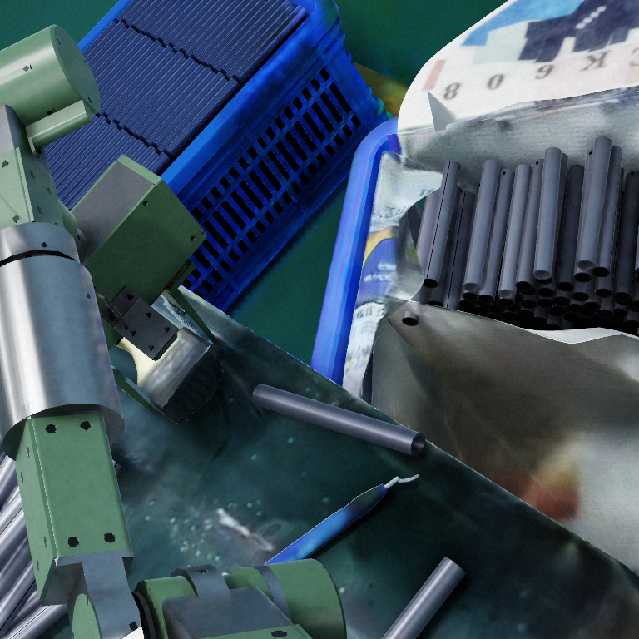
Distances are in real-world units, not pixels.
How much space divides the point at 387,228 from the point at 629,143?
0.777 ft

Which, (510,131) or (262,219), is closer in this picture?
(510,131)

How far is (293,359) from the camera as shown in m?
1.029

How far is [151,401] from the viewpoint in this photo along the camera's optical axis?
103.3 cm

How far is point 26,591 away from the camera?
988 millimetres

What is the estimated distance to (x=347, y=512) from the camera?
0.917m

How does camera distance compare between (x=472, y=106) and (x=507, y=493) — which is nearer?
(x=507, y=493)

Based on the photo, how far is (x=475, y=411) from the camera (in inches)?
57.71

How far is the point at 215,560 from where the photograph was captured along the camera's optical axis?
0.961 m

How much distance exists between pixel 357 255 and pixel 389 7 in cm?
126.2

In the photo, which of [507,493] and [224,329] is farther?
[224,329]

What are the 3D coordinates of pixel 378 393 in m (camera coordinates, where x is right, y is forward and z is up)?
(0.053, 1.316, -0.068)

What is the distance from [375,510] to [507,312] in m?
0.456

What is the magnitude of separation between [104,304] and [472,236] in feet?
1.545

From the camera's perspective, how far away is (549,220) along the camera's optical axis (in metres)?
1.286

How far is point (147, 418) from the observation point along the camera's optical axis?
1064mm

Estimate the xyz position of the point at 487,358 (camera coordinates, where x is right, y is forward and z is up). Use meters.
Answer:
(0.157, 1.351, -0.036)

